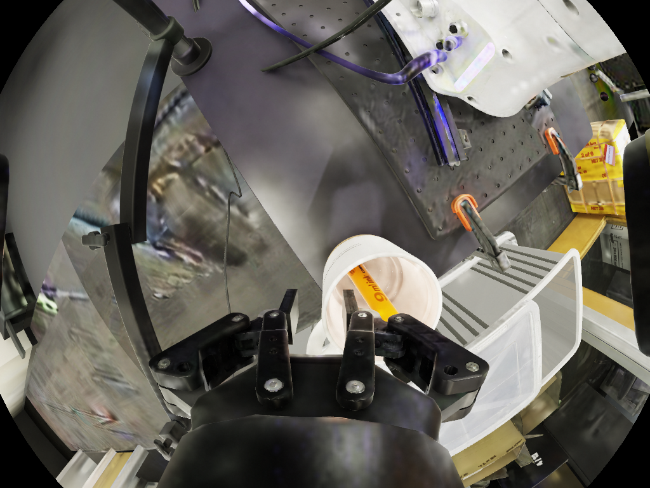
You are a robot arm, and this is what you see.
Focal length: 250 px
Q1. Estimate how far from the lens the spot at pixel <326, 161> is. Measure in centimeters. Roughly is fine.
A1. 25

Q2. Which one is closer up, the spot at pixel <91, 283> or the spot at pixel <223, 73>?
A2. spot at pixel <223, 73>

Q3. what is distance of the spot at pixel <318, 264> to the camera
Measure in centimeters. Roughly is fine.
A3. 27

